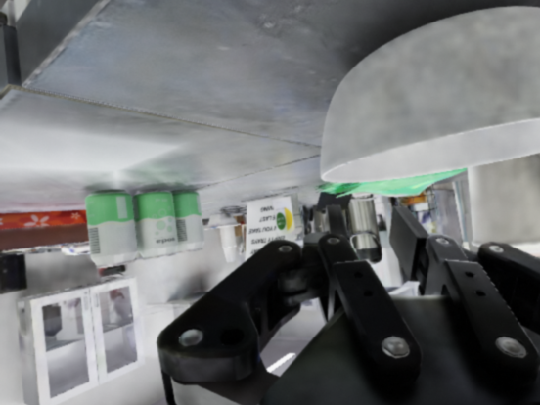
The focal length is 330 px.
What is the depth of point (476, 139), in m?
0.272
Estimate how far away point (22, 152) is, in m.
0.285
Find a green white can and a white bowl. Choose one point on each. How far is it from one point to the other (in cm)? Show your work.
Green white can: pixel (105, 231), depth ≈ 50.8 cm
White bowl: pixel (522, 98), depth ≈ 12.4 cm
Difference across the image ≈ 41.1 cm
Depth difference = 50.8 - 12.4 = 38.4 cm
Distance = √(difference across the image² + depth difference²) = √(41.1² + 38.4²) = 56.2 cm
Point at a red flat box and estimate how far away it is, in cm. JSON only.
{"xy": [23, 220], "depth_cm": 64.3}
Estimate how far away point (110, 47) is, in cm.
15.4
